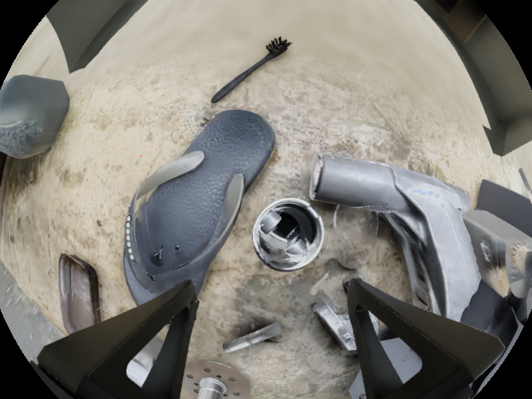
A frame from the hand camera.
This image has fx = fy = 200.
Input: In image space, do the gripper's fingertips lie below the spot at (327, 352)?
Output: no
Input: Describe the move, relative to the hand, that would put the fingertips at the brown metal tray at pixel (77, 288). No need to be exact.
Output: 0.31 m left, 0.13 m down, 0.07 m forward
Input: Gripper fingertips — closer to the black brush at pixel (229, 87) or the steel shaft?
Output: the steel shaft
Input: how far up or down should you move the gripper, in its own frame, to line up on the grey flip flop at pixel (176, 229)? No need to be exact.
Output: 0.02 m down
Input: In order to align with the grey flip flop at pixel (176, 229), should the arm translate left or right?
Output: left
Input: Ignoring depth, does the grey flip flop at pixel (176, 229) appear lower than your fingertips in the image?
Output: no
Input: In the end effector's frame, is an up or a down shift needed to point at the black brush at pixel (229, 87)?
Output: up
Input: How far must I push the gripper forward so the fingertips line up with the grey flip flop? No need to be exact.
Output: 0.11 m
